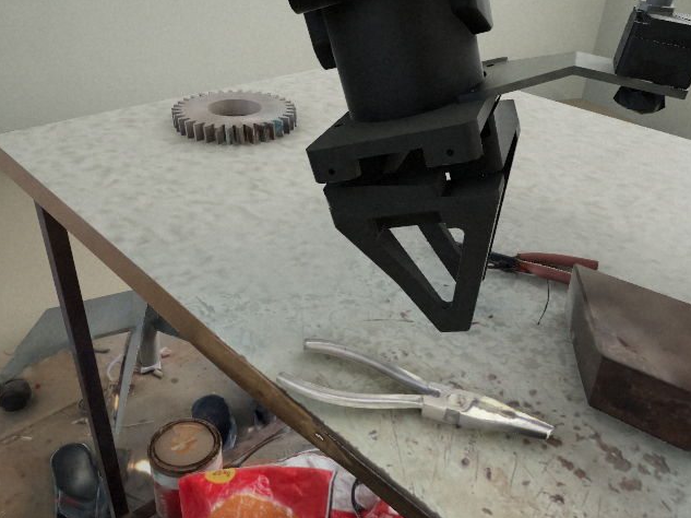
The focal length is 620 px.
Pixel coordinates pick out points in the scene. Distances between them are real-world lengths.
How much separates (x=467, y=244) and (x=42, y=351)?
143.3 centimetres

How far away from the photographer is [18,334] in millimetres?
1583

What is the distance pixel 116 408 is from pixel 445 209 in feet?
3.743

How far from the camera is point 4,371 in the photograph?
4.732ft

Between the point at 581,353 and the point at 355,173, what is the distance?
0.707 feet

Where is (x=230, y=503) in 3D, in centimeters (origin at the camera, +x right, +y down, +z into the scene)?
(-14.9, 31.8, 80.4)

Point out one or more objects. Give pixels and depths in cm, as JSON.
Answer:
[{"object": "toothed metal ring", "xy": [278, 118], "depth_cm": 66.9}, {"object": "steel pliers", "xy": [459, 408], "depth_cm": 32.7}]

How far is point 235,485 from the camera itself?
2.718ft

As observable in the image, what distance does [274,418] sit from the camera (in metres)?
1.344

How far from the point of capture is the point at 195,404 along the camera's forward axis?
1.367 m

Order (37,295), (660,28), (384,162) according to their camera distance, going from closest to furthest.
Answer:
(660,28) → (384,162) → (37,295)

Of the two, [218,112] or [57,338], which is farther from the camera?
[57,338]

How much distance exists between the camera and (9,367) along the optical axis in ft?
4.739

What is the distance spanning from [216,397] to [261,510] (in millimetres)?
616

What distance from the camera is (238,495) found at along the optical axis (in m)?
0.815

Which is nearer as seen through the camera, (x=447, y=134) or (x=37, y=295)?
(x=447, y=134)

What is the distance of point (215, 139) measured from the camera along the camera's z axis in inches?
25.80

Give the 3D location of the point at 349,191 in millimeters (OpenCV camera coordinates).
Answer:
(2, -26, 239)
